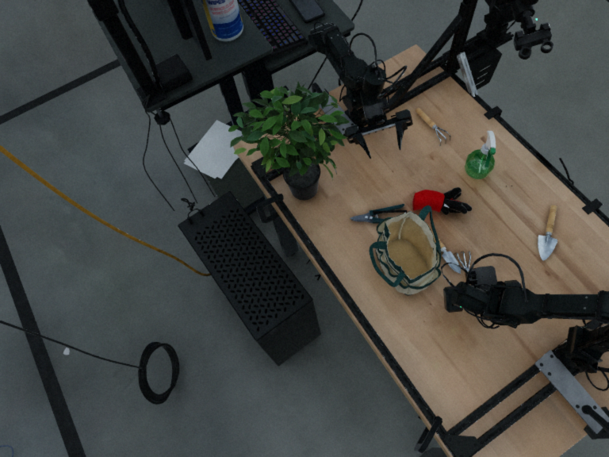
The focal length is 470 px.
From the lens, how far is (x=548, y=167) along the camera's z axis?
4.644 feet

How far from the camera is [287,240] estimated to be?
2148mm

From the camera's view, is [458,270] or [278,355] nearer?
[458,270]

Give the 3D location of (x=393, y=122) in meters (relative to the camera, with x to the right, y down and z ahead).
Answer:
(0.249, -0.296, 1.310)

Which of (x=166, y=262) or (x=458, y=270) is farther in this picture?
(x=166, y=262)

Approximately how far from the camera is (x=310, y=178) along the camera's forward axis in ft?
4.492

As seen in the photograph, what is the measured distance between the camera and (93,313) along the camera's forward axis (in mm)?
2286

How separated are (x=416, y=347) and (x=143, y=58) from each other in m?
1.244

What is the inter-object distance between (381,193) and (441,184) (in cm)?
18.2

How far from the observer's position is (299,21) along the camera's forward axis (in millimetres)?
1653

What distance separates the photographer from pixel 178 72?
4.731 ft

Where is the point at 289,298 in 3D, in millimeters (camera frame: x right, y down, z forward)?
(-51, 243, 1622)

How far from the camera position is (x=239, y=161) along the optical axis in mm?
2455

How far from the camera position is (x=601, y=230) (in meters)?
1.319

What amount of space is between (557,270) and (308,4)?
1198 millimetres

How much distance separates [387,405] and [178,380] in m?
0.932

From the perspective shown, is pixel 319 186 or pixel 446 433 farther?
pixel 319 186
